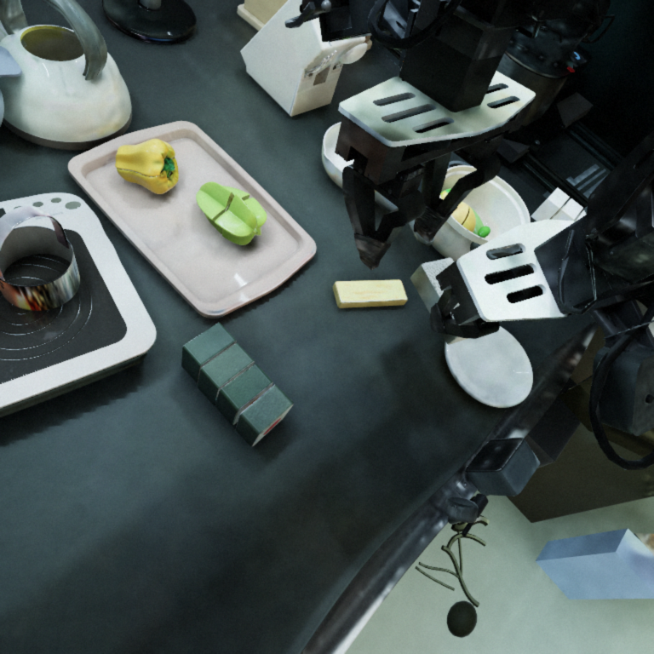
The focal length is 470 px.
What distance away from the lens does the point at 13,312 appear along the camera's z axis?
0.336 m

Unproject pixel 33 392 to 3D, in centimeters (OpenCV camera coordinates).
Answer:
(-19.7, 4.4, 31.4)

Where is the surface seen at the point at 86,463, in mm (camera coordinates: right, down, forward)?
(-171, 97, 333)

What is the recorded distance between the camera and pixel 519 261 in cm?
29.7

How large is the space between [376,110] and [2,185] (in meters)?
0.364

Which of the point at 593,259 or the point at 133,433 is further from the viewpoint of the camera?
the point at 133,433

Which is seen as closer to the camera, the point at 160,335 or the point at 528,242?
the point at 528,242

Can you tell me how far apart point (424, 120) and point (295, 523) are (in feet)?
0.952

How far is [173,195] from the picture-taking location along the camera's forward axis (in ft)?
1.543

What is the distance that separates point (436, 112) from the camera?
0.874 ft

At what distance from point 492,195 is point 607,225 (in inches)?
14.22

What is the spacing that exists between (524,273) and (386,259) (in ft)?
0.568

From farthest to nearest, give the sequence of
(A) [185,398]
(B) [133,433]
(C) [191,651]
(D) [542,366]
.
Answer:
(D) [542,366], (A) [185,398], (B) [133,433], (C) [191,651]

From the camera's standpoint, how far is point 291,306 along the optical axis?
450 mm

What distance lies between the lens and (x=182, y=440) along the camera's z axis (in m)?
0.360

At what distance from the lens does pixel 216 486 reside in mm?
350

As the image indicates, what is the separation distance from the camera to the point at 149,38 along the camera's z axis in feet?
1.889
